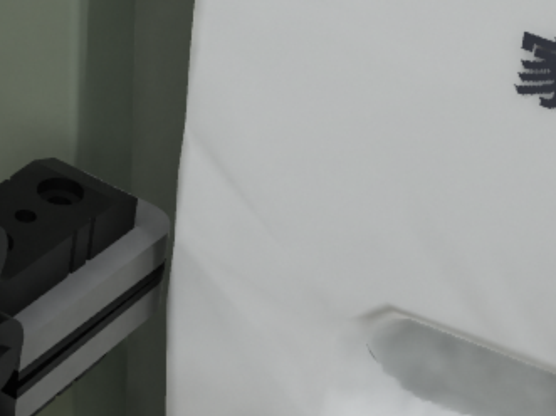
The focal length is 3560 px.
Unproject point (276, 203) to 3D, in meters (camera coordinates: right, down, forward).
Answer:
(0.000, -0.001, 0.463)

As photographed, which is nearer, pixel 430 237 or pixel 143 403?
pixel 430 237

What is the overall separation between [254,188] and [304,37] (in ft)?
0.085

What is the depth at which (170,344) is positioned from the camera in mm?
486

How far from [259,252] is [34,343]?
3.2 cm

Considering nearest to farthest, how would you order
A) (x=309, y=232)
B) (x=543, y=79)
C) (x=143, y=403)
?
1. (x=543, y=79)
2. (x=309, y=232)
3. (x=143, y=403)

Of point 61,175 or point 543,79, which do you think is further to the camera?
point 61,175

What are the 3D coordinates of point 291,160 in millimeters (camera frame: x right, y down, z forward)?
(2, -6, 458)

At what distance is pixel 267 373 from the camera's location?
1.574ft

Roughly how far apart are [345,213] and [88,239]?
3.7cm

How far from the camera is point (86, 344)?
47.6 cm

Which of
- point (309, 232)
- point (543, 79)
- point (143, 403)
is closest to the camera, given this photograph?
point (543, 79)

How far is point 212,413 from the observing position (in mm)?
489

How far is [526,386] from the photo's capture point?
1.559 feet

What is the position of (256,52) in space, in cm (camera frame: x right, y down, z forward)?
(-0.3, -2.0, 45.2)

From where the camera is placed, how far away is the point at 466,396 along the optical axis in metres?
0.482

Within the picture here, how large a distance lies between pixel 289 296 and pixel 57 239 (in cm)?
3.2

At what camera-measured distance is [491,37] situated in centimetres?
43.4

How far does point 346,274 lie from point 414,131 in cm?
2.6

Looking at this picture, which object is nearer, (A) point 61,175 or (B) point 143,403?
(A) point 61,175

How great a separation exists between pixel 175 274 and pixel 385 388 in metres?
0.033

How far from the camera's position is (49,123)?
0.493 metres

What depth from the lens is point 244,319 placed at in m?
0.476
